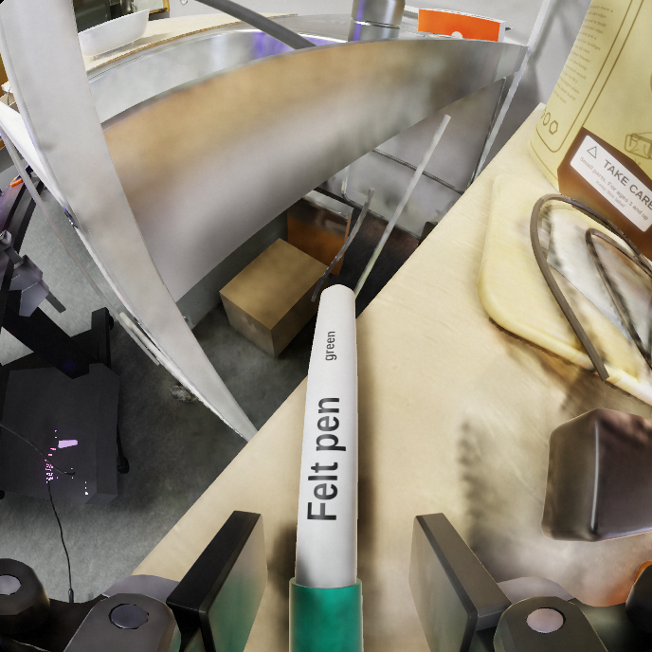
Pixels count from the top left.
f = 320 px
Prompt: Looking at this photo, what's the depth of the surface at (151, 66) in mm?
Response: 362 millimeters.

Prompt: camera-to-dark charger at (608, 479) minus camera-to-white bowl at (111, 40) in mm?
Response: -293 millimeters.

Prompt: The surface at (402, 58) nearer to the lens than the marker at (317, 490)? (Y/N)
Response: N.

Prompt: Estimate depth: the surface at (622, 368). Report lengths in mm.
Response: 96 millimeters.

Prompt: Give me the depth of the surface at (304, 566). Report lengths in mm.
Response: 60 millimeters.

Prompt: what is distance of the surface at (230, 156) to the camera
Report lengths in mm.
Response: 117 millimeters.

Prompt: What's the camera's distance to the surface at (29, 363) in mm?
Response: 868 millimeters.

